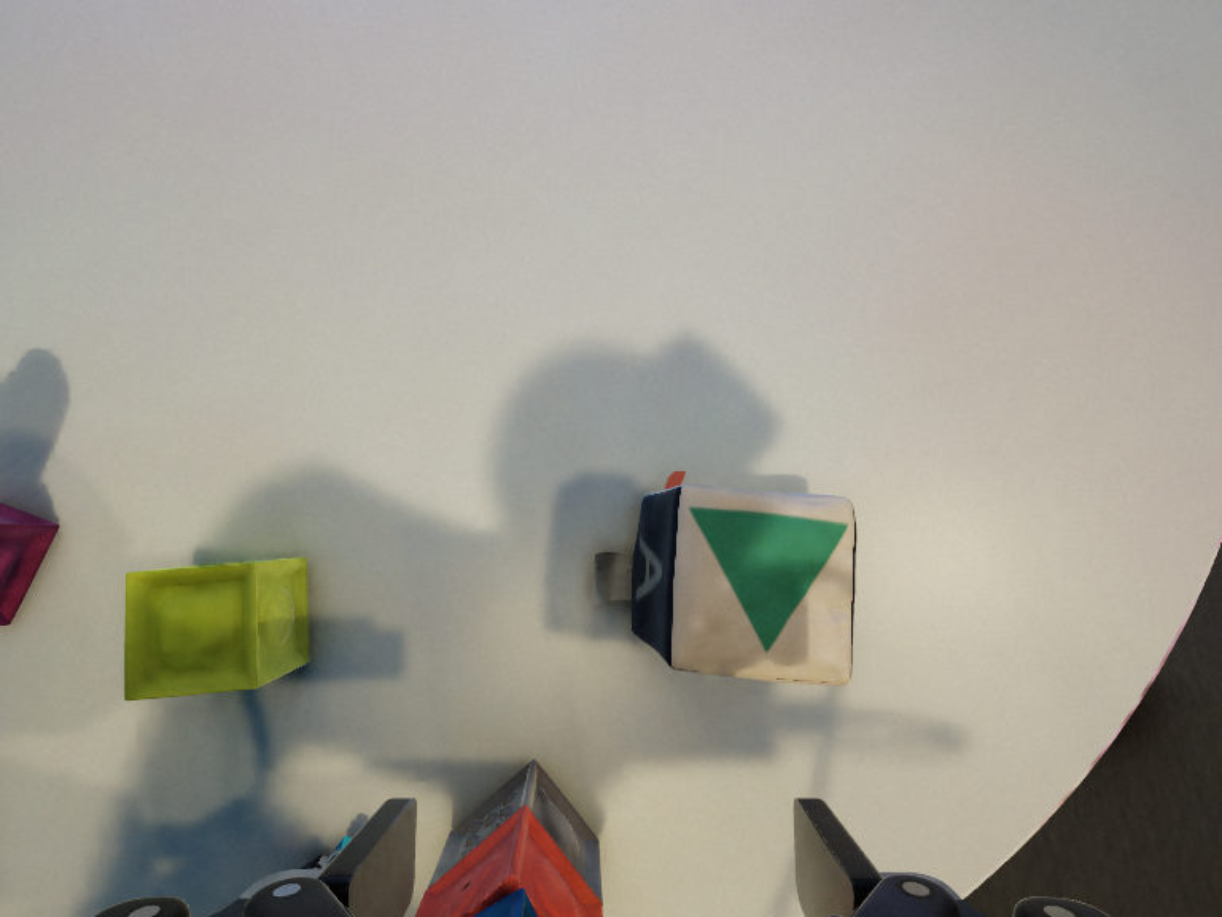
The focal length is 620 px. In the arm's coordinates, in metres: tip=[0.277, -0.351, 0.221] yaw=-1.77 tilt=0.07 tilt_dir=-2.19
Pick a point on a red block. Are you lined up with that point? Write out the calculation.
Red block: pixel (551, 892)
Spot straight below the gripper: (588, 663)
Offset right in the image ≈ -0.016 m
Offset up in the image ≈ -0.064 m
Image right, in the arm's axes = (cos(yaw), sin(yaw)) = (cos(-1.77), sin(-1.77)) = (-0.198, -0.980)
Image up, in the arm's axes = (-sin(yaw), cos(yaw)) = (0.980, -0.198)
Move = offset right · image right + offset up · image up = -0.016 · (-0.198, -0.980) + (-0.064) · (0.980, -0.198) = (-0.060, 0.028) m
New position = tip + move = (0.277, -0.351) + (-0.060, 0.028) = (0.217, -0.323) m
Distance to move = √((-0.060)² + 0.028²) = 0.066 m
Lined up (within 0.02 m)? 0.066 ≥ 0.02, so no
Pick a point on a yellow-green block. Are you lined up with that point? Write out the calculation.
Yellow-green block: pixel (217, 602)
Spot straight below the gripper: (588, 663)
Offset right in the image ≈ -0.163 m
Offset up in the image ≈ 0.039 m
Image right, in the arm's axes = (cos(yaw), sin(yaw)) = (cos(-1.77), sin(-1.77)) = (-0.198, -0.980)
Image up, in the arm's axes = (-sin(yaw), cos(yaw)) = (0.980, -0.198)
Move = offset right · image right + offset up · image up = -0.163 · (-0.198, -0.980) + 0.039 · (0.980, -0.198) = (0.070, 0.152) m
New position = tip + move = (0.277, -0.351) + (0.070, 0.152) = (0.347, -0.199) m
Distance to move = √(0.070² + 0.152²) = 0.167 m
Lined up (within 0.02 m)? 0.167 ≥ 0.02, so no
